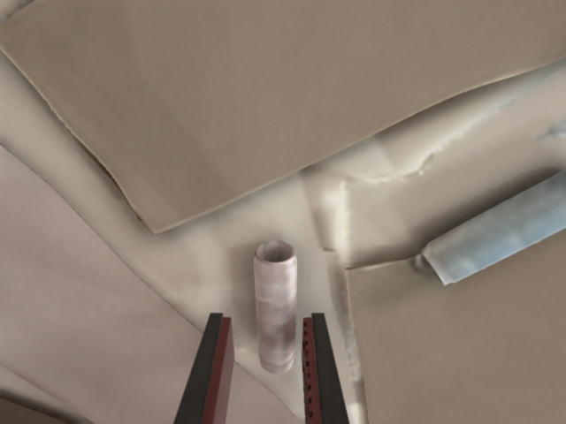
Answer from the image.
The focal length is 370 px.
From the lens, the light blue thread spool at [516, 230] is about 11.3 cm away.
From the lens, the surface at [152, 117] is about 10.8 cm away.
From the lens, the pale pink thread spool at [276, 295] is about 12.7 cm away.
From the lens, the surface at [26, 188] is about 12.3 cm away.
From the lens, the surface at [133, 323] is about 15.2 cm away.
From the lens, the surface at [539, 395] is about 17.1 cm away.
